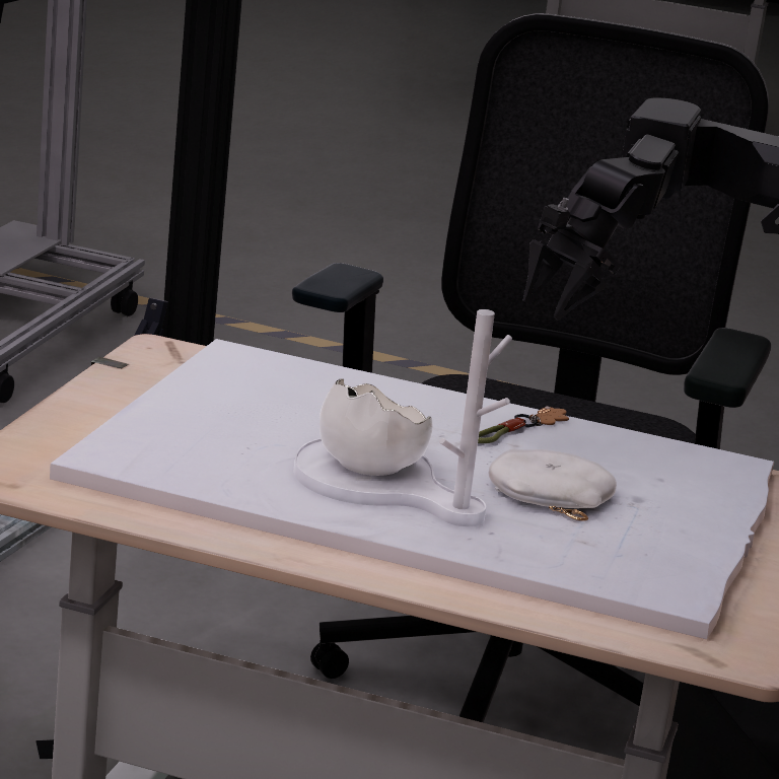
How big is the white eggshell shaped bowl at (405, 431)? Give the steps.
Real size ≈ 13.2 cm
Edges: (321, 406), (419, 458)
Size in pixels = √((419 - 321)² + (458 - 406)²) = 111 px
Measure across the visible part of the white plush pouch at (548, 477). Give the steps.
Real size ≈ 14.8 cm
Edges: (494, 459), (609, 498)
Size in pixels = √((609 - 494)² + (498 - 459)²) = 121 px
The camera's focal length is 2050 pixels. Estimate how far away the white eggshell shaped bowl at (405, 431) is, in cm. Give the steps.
Depth = focal length × real size / size in pixels = 2050 × 13.2 / 111 = 243.8 cm
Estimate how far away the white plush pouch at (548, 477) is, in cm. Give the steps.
Depth = focal length × real size / size in pixels = 2050 × 14.8 / 121 = 250.7 cm
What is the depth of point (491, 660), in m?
3.157
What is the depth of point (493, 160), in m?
3.303
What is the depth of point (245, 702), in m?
2.511
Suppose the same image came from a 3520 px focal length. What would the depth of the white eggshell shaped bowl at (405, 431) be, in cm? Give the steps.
Depth = focal length × real size / size in pixels = 3520 × 13.2 / 111 = 418.6 cm
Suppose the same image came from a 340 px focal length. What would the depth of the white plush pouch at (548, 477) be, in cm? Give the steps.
Depth = focal length × real size / size in pixels = 340 × 14.8 / 121 = 41.6 cm
